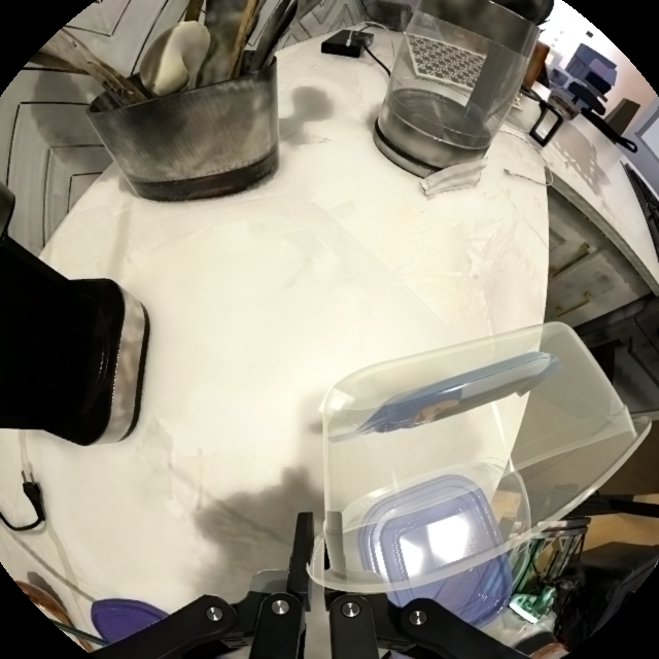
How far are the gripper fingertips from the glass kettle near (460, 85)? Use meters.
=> approx. 0.344 meters
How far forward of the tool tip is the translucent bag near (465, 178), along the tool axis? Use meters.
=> approx. 0.249 meters
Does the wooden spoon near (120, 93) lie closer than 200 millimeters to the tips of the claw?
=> no
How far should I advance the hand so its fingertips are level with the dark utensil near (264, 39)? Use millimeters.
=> approx. 127 millimeters
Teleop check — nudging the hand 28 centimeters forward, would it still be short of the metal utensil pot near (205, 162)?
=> no
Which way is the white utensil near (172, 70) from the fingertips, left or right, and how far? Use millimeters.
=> 121 millimeters left
